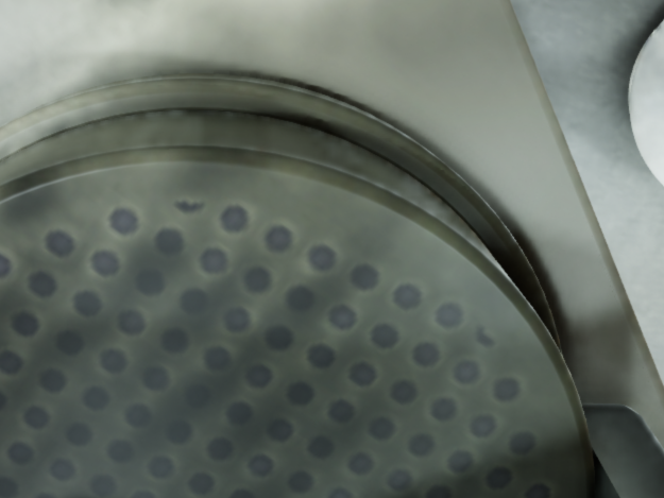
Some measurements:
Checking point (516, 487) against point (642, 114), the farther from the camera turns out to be point (642, 114).
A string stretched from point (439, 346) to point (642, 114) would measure 0.19 m.
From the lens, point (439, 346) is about 0.06 m away.
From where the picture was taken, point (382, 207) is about 0.06 m away.
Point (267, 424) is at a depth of 0.06 m.
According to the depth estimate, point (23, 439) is 0.06 m from the camera.
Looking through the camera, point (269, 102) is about 0.07 m away.
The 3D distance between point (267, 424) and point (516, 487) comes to 0.02 m.
